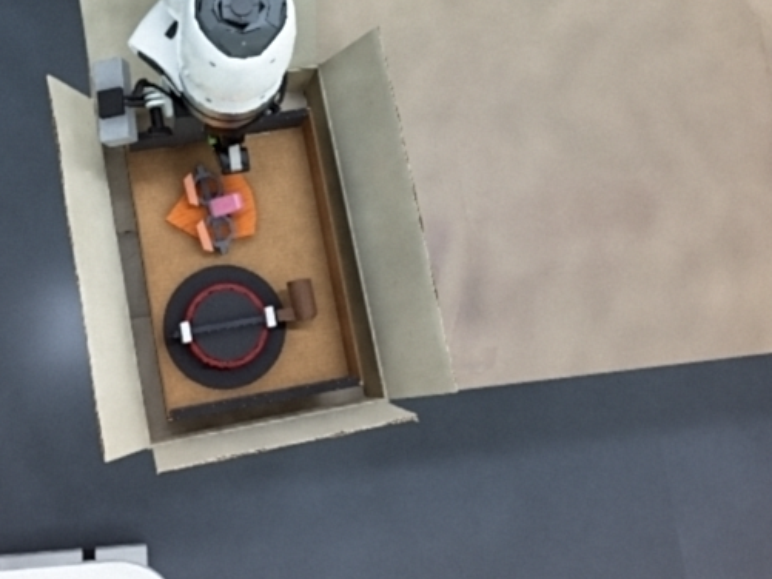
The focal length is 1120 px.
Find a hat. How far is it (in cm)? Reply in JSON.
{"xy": [234, 296], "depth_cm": 109.9}
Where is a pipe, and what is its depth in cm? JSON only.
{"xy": [302, 294], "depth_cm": 109.2}
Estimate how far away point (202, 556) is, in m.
2.010
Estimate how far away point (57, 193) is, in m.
2.122
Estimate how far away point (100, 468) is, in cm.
202.4
